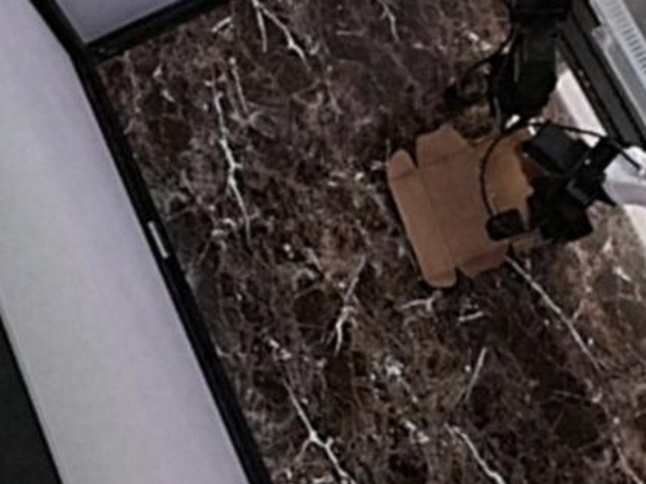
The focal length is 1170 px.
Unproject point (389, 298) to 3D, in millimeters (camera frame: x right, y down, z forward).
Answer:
(104, 89, 1832)

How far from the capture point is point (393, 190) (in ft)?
6.107

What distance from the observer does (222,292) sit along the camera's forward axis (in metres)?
1.869

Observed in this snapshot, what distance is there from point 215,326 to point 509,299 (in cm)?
46.4

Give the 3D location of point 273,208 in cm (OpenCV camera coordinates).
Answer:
(-8.0, -5.3, 190.2)

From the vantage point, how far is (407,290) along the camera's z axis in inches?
72.12

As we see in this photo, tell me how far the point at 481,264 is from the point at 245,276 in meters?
0.378

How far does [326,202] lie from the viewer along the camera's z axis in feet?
6.214

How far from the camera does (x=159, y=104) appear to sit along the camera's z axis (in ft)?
6.516

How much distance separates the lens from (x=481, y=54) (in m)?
1.939

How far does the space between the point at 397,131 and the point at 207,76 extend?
1.112 ft

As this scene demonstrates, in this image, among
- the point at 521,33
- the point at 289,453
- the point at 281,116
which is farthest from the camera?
the point at 281,116

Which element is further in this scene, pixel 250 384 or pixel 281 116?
pixel 281 116

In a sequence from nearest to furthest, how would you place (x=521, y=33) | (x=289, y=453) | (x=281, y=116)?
(x=521, y=33)
(x=289, y=453)
(x=281, y=116)

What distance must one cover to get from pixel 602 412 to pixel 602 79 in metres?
0.540

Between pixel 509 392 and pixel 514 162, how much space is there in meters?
0.367

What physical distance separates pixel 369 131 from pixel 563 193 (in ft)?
1.267

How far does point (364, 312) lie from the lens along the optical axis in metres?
1.830

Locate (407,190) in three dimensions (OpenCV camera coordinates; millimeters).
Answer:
(134, -80, 1854)

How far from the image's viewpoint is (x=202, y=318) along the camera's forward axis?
1883mm

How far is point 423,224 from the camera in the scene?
72.18 inches

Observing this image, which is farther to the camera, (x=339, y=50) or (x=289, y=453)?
(x=339, y=50)
